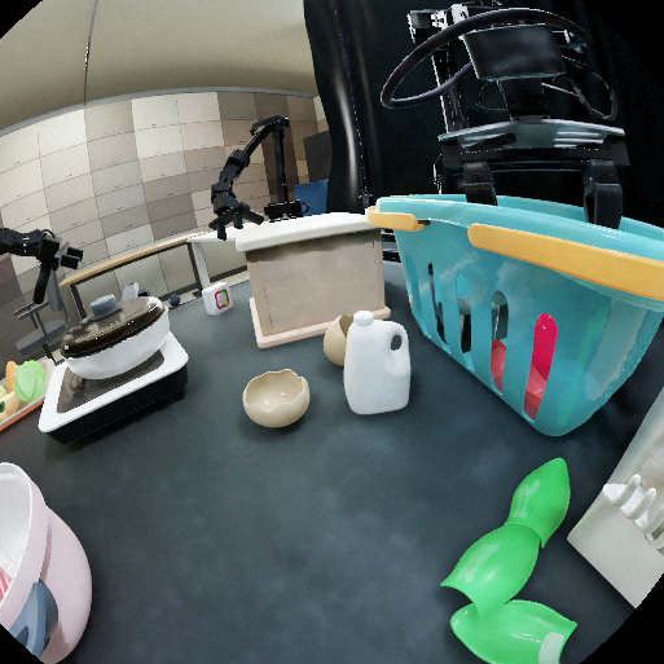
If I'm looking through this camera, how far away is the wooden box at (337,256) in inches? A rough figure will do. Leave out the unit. 11
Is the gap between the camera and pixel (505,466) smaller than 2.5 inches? no
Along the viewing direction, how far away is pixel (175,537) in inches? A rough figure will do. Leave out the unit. 4
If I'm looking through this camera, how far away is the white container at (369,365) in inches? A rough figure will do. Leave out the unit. 7
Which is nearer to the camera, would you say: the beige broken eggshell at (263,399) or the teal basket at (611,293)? teal basket
